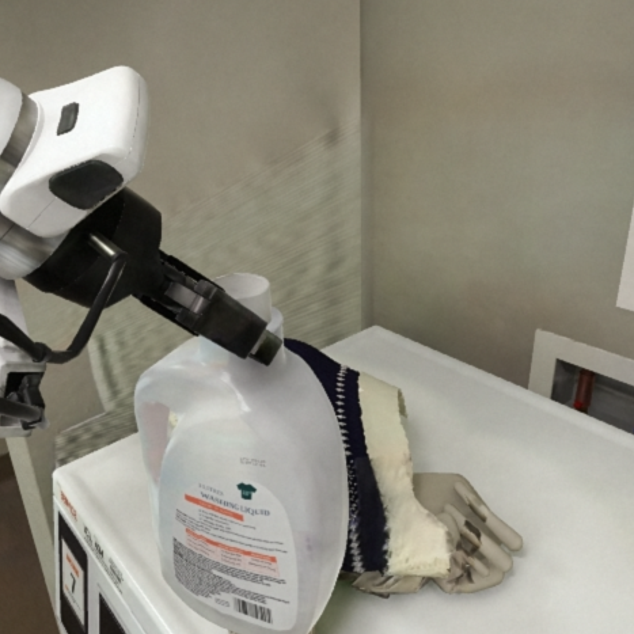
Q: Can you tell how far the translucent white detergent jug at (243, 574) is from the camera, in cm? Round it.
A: 48
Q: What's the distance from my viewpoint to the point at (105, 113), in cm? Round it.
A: 27
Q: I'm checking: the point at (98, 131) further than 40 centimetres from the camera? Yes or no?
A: No
